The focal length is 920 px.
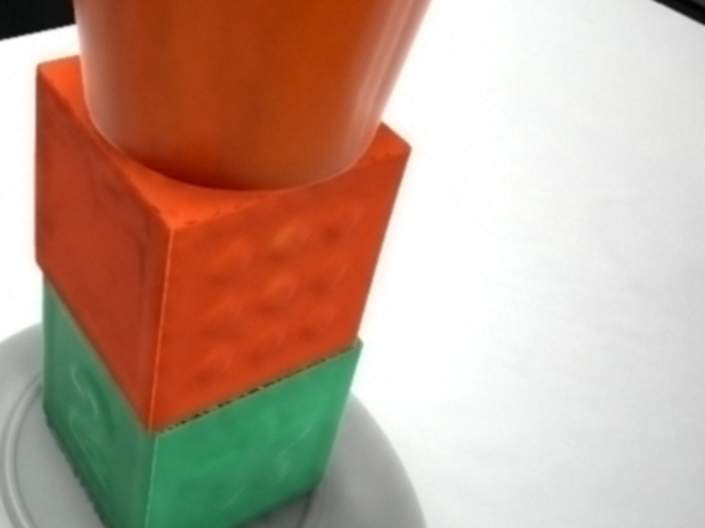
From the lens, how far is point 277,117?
14.4cm

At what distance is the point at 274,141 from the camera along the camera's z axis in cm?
14.8

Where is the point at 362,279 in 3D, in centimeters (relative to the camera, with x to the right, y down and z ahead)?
(0.1, 0.3, 19.5)

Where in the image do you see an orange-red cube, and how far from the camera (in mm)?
(133,232), 158 mm

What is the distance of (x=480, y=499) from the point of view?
346mm

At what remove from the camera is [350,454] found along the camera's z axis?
0.860 feet

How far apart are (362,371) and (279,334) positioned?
7.54 inches

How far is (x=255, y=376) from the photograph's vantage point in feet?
0.631

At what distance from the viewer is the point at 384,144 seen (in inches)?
6.85

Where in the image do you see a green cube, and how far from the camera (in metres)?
[243, 444], 0.207 metres

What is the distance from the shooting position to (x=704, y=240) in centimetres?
49.0

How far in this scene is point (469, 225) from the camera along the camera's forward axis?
460 millimetres

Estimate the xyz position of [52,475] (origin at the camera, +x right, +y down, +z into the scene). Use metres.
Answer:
(-0.076, 0.054, 0.233)
